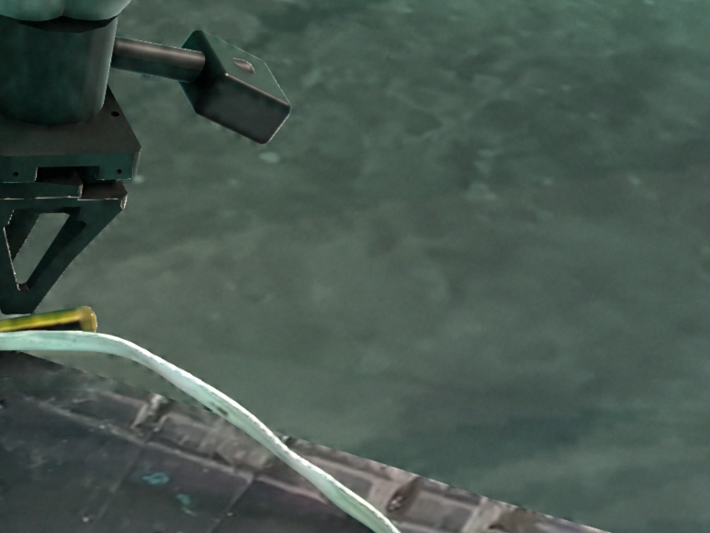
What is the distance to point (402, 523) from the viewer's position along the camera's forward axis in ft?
5.276

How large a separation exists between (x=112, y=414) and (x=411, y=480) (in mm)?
134

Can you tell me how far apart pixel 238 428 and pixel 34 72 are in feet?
0.613

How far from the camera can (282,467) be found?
1.634 m

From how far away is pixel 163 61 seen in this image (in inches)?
63.94

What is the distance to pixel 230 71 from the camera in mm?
1628

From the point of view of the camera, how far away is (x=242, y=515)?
1607 mm

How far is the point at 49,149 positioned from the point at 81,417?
13.6 centimetres

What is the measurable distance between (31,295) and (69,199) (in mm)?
64

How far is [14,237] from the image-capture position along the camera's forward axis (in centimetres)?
167.9

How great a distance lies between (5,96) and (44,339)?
0.371 feet

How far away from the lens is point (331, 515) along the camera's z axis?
1610 mm

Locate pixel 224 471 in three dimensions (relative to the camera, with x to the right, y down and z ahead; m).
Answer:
(-0.056, 0.088, 1.629)

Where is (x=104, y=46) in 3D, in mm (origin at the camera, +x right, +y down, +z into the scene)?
(-105, -92, 1590)

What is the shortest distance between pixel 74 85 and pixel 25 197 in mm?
52

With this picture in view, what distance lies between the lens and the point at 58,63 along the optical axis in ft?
5.184

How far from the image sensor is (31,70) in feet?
5.187

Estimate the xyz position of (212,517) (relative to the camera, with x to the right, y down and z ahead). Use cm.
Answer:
(-6.0, 10.6, 160.4)
